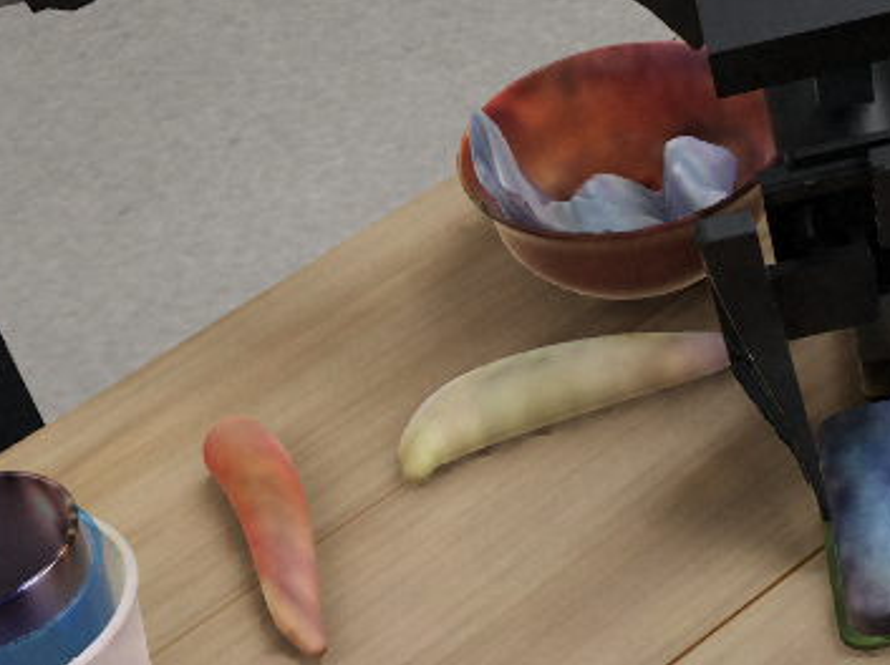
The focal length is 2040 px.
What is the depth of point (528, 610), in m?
0.777
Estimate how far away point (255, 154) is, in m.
1.861
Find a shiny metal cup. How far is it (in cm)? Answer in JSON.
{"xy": [28, 555], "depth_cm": 72.8}
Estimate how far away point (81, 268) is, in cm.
177.6
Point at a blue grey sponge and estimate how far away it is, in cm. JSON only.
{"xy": [888, 469], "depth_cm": 77.5}
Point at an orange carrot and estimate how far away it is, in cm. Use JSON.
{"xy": [263, 497], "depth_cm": 80.3}
